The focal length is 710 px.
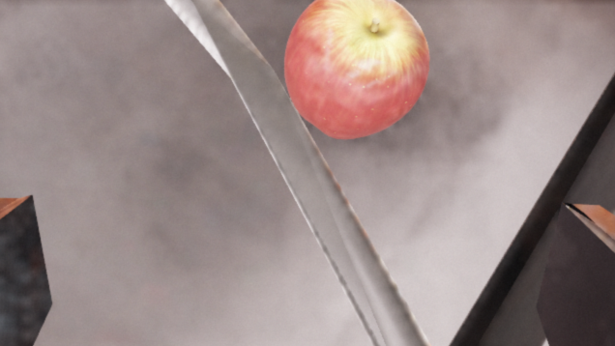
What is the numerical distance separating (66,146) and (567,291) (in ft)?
1.072

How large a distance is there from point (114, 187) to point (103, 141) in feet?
0.089

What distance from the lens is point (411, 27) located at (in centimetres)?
34.7

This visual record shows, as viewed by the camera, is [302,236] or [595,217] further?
[302,236]

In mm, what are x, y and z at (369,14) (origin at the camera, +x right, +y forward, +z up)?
(31, 347, 78)

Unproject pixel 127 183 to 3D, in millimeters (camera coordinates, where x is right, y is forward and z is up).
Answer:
(-98, 383, -6)

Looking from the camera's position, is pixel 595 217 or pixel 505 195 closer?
pixel 595 217

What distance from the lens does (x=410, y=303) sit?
380 millimetres

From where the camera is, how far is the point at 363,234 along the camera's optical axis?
0.103 feet

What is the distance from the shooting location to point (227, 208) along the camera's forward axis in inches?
15.16

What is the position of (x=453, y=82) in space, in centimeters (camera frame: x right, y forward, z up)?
(8.8, 42.3, 5.4)

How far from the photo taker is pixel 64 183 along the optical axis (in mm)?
379

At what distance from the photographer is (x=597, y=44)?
442 mm

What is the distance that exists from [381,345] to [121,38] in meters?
0.404

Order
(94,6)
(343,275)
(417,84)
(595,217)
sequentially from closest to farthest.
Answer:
1. (343,275)
2. (595,217)
3. (417,84)
4. (94,6)

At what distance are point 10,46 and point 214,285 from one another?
17.9 centimetres

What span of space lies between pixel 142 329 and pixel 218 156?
0.331 feet

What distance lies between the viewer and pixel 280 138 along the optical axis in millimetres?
32

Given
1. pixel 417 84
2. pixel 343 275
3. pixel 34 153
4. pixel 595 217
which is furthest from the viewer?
pixel 34 153

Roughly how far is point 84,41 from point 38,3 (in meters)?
0.036

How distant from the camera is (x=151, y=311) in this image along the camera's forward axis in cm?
36.4

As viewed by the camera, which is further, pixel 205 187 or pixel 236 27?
pixel 205 187

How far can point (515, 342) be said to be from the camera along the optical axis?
1.138 ft
